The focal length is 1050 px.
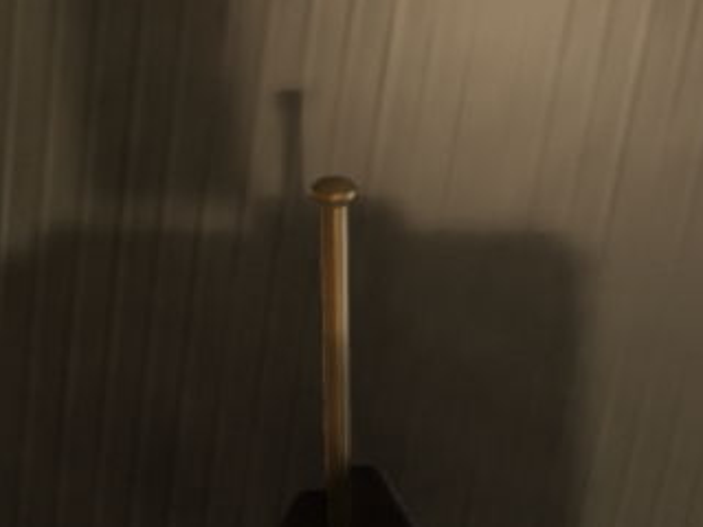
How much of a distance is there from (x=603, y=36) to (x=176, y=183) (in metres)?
0.06

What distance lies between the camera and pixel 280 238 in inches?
5.87

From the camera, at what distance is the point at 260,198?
0.15m

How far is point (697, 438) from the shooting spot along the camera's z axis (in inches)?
6.26

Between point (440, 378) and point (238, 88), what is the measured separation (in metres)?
0.05

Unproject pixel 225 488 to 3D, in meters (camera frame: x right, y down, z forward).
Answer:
(-0.019, 0.034, 0.162)

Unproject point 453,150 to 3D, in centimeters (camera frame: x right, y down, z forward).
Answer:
(1.4, -1.6, 14.5)

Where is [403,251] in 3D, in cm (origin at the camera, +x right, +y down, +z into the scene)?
(0.7, -0.2, 15.0)

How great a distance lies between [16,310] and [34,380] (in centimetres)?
1.1

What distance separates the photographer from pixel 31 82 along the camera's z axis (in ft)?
0.47

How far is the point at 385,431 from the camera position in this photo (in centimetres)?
15.9

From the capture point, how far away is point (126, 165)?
146 millimetres

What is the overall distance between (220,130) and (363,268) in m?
0.03

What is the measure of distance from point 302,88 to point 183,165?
2.0 cm

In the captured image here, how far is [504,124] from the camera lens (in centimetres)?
14.4

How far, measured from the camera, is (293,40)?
0.14 metres

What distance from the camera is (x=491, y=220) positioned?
0.486ft

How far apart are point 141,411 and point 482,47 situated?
0.238 feet
